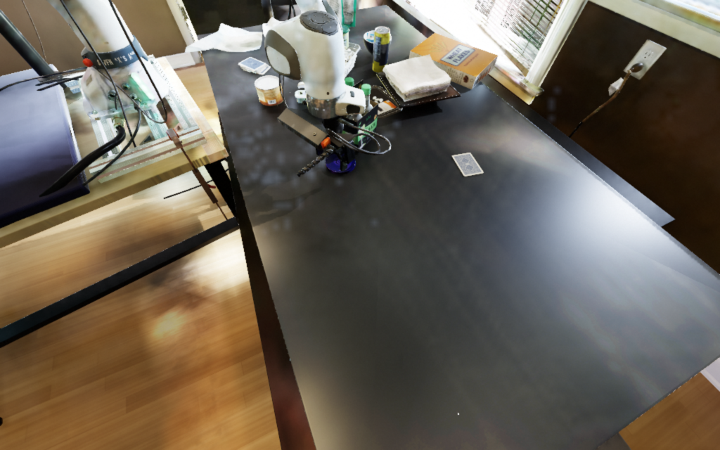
### Need depth of the dark tray seen at (452, 91) from the camera. Report lengths in centimeters. No need to be exact.
100cm

### Could you figure out which of the orange tin seen at (266, 95) and point (380, 435) is farther away?
the orange tin seen at (266, 95)

### What's farther from the viewpoint: the drink can seen at (379, 65) or point (716, 303)?
the drink can seen at (379, 65)

